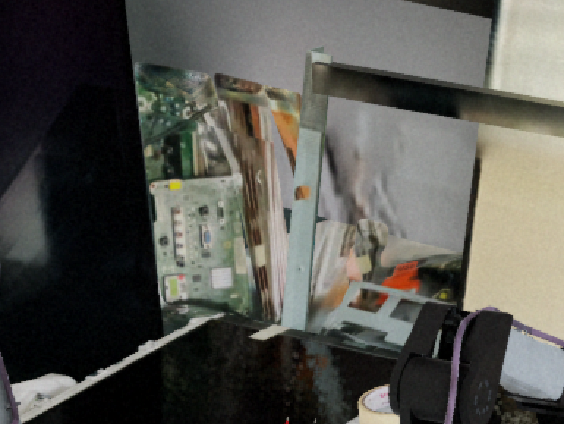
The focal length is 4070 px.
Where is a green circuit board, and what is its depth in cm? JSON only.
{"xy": [208, 234], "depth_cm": 550.8}
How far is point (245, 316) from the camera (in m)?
5.49
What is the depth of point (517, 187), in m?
5.20
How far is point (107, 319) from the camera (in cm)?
530.2
